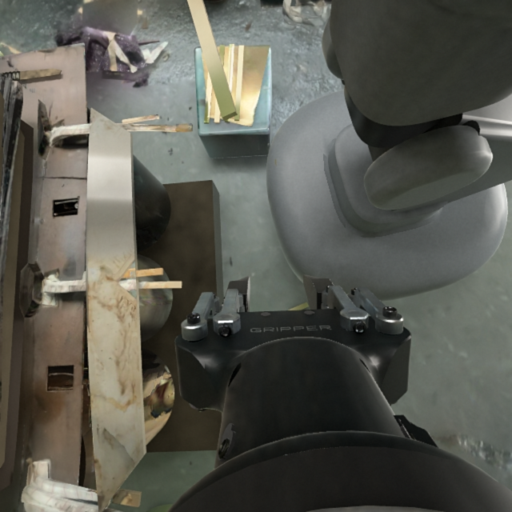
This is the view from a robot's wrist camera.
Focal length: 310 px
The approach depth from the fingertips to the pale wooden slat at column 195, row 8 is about 127 millimetres.
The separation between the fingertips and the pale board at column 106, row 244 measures 299 millimetres.
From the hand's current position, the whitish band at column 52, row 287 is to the left.
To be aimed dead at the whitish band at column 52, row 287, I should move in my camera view down.
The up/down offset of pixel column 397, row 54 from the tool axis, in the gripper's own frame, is 166 millimetres up.
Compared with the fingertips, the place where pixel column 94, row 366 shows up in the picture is lower.
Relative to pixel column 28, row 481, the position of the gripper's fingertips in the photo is higher.
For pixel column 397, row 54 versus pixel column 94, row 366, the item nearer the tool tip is pixel column 397, row 54.
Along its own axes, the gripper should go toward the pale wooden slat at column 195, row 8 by 77 millimetres left and 244 millimetres up.
